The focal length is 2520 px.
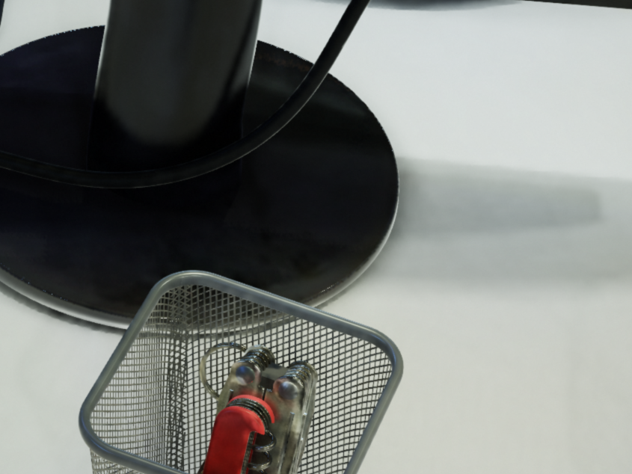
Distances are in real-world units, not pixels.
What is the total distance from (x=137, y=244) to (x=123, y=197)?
0.028m

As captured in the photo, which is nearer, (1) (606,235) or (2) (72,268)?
(2) (72,268)

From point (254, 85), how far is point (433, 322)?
0.505 feet

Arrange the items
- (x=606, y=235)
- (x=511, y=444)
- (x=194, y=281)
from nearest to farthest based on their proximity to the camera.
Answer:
(x=194, y=281)
(x=511, y=444)
(x=606, y=235)

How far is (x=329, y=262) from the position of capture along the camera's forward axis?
43.00 inches

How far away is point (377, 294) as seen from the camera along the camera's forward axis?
1.095 meters

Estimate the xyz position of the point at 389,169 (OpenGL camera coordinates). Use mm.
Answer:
(33, 31, -1140)

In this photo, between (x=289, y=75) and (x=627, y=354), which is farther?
(x=289, y=75)

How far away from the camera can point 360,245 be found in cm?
110.3

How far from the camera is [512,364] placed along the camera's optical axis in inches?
42.32

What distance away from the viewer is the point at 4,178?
3.601ft

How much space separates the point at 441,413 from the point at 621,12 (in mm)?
298

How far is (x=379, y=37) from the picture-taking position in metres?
1.223

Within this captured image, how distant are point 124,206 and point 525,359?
18.5 cm

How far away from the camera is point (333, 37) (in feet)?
3.490

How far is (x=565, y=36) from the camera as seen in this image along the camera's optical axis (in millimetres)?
1241

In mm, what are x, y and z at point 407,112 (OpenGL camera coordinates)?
(43, 59, -1185)
